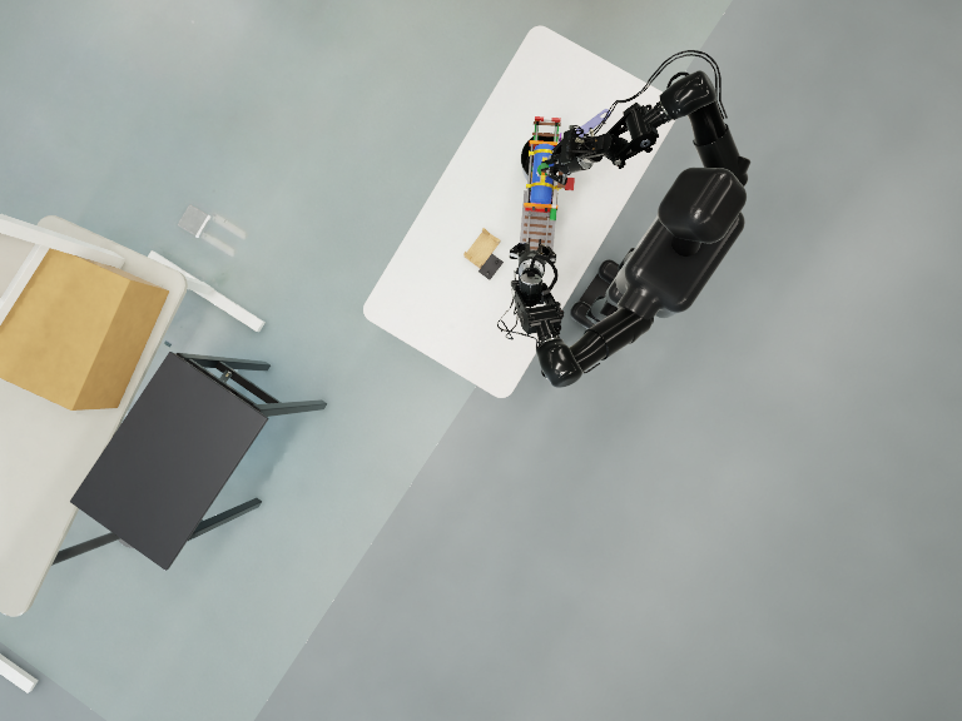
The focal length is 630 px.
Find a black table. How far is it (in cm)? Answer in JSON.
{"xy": [169, 467], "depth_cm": 214.6}
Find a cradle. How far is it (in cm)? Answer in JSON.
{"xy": [486, 265], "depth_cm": 217.6}
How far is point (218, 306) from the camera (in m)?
2.946
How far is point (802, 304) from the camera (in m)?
2.859
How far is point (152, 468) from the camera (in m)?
2.149
